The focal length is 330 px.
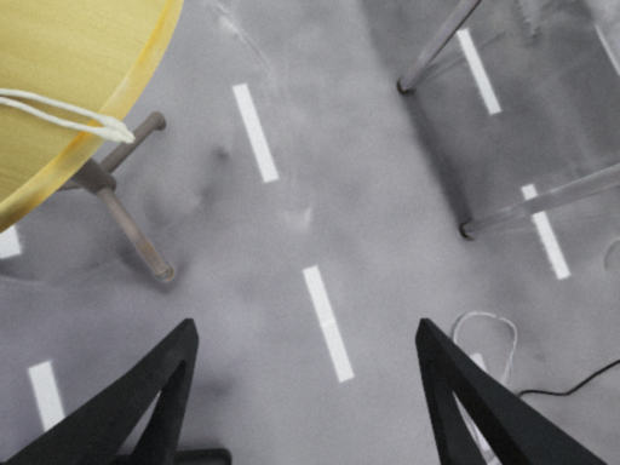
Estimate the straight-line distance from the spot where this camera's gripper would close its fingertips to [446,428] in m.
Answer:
0.059

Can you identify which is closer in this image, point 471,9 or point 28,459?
point 28,459

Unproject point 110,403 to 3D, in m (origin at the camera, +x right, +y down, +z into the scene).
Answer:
(-0.051, 0.044, 0.085)

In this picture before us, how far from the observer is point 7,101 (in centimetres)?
17.9

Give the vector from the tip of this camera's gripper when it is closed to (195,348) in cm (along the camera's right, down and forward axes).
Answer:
(-4.5, 0.8, -0.1)

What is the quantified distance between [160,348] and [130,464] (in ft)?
0.123

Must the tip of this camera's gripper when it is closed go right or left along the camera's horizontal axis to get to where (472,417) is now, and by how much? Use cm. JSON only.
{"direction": "right", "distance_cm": 4.6}

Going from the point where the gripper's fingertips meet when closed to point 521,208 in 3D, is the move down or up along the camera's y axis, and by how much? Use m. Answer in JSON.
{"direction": "up", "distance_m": 0.096}

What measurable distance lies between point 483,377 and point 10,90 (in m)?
0.260

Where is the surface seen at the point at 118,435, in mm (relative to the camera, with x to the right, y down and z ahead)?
(-48, 51, 82)

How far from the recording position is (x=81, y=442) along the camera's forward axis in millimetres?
74

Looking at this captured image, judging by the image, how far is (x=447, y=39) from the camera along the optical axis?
85.6 cm

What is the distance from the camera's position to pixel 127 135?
0.617ft

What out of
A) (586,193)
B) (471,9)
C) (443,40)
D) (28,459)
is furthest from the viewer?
(443,40)

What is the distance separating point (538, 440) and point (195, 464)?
82.9 centimetres

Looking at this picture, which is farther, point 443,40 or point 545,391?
point 545,391

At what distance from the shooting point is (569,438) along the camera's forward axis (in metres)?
0.075

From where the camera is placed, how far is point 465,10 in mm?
770

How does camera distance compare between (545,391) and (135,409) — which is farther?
(545,391)

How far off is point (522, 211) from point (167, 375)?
899 millimetres

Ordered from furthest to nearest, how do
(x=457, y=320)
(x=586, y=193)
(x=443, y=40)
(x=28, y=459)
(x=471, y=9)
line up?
(x=457, y=320) > (x=443, y=40) > (x=471, y=9) > (x=586, y=193) > (x=28, y=459)

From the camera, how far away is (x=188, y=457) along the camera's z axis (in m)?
0.717

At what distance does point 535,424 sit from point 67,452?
0.107 m

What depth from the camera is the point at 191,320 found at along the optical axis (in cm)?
12.8

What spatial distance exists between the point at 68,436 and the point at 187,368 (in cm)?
4.9

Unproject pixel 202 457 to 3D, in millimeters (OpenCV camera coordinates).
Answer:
(-234, 490, 720)

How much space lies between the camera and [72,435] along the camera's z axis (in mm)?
76
